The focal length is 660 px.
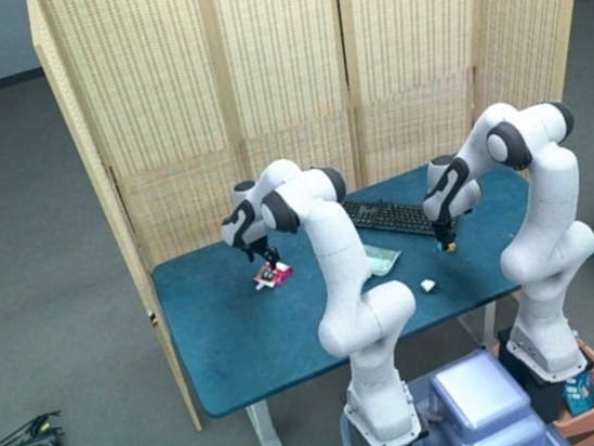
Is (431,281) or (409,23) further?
(409,23)

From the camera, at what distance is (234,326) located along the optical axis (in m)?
2.115

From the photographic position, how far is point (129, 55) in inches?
88.67

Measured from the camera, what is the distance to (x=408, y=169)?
294.3 centimetres

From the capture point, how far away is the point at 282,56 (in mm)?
2469

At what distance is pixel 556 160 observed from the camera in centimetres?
148.9

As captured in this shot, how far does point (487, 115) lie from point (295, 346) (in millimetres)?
887

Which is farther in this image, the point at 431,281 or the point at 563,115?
the point at 431,281

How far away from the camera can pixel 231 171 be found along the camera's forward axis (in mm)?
2659

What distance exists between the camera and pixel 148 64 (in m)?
2.293

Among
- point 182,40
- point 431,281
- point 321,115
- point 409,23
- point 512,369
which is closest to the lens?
point 512,369

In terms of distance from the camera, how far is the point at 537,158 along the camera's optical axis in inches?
59.47

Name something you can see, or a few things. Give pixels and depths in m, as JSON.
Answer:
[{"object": "drink pouch", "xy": [268, 275], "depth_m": 2.233}]

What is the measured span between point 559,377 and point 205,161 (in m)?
1.486

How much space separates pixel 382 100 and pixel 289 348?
3.825 ft

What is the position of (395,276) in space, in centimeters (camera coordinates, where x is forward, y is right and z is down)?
(218.6, 32.4, 17.6)

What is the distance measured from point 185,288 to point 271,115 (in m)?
0.772

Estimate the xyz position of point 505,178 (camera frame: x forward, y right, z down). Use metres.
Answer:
(2.501, 0.789, -0.170)
